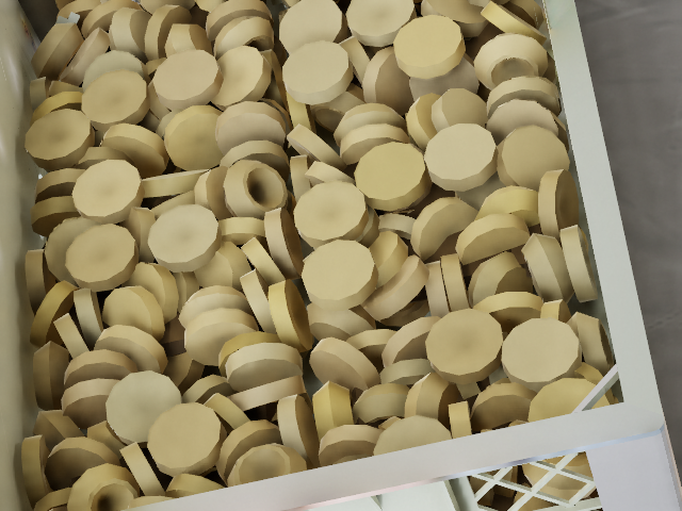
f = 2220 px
**Checking: how far is point (262,381) from my camera right now? Answer in millimetres. Format: JSON**
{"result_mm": 1105}

**From this vantage point, how far off is point (187,283)? Answer in millimetres. Format: JSON**
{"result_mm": 1138}

**Could you estimate how far point (667,328) is from the camera? Answer in millimetres. Format: JSON**
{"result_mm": 1104}

**Find the depth of point (54,231). Answer in millimetres. Format: JSON**
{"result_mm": 1167}

**the depth at point (281,25)? Answer in millimetres. Format: JSON**
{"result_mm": 1223}

**In this picture, how far from the camera is point (515,415)? Answer in millimetres. Format: JSON**
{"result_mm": 1048}

**From where this photo was taken, how far away is point (139,335)? Answer in millimetres. Format: JSON**
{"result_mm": 1116}

